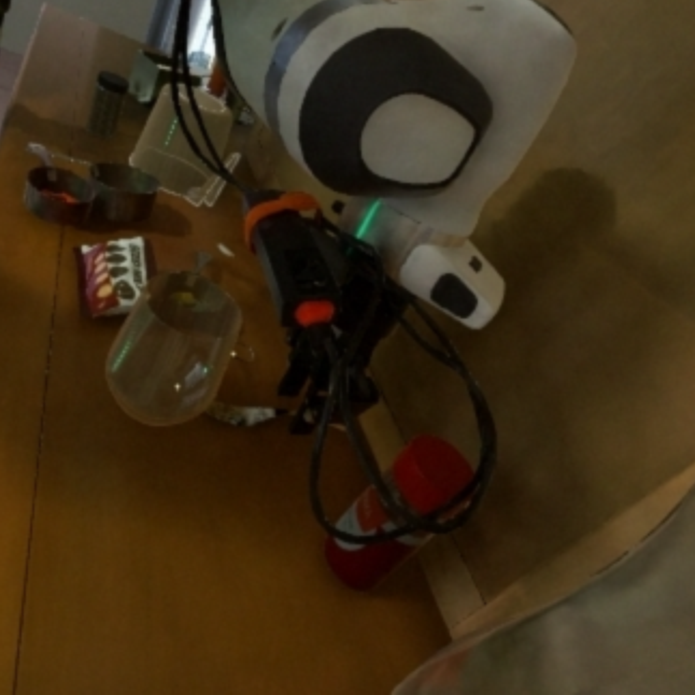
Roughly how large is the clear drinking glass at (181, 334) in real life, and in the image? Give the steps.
Actual size ≈ 12.0 cm
Endpoints: (138, 421), (208, 282)
Size in pixels = √((208 - 138)² + (421 - 282)²) = 156 px
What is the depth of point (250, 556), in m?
0.38
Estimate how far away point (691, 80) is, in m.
0.35
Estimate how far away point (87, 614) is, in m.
0.31
